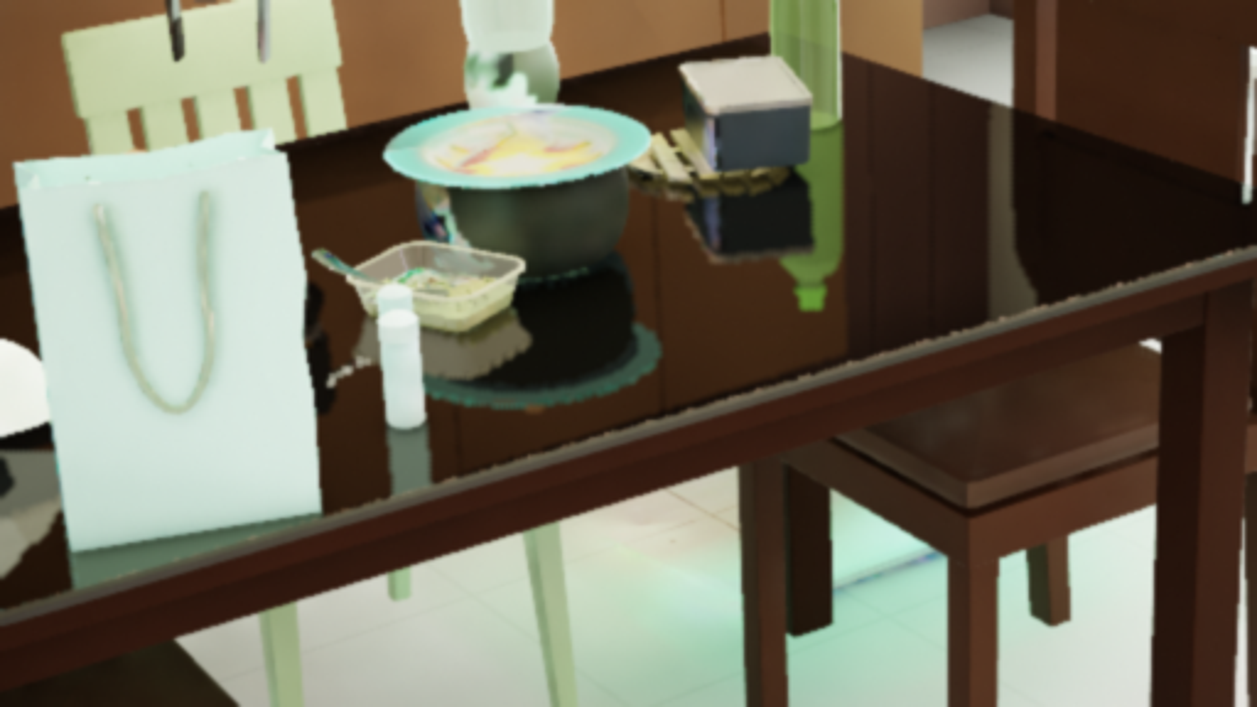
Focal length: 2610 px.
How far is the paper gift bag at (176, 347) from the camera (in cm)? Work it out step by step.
Actual size ≈ 28.9 cm
Edges: (149, 152), (203, 529)
Apparent size = √((203 - 149)² + (529 - 152)²) = 381 px
Distance = focal length × actual size / apparent size = 2610 × 28.9 / 381 = 198.0 cm
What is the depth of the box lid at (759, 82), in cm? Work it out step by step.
Actual size ≈ 11.8 cm
Edges: (690, 89), (800, 79)
Apparent size = √((800 - 690)² + (89 - 79)²) = 110 px
Distance = focal length × actual size / apparent size = 2610 × 11.8 / 110 = 280.0 cm
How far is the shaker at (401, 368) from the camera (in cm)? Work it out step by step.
Actual size ≈ 9.8 cm
Edges: (397, 309), (405, 426)
Apparent size = √((405 - 397)² + (426 - 309)²) = 117 px
Distance = focal length × actual size / apparent size = 2610 × 9.8 / 117 = 218.6 cm
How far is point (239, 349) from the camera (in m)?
1.956
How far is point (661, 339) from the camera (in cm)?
231.2
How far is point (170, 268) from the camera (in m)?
1.922
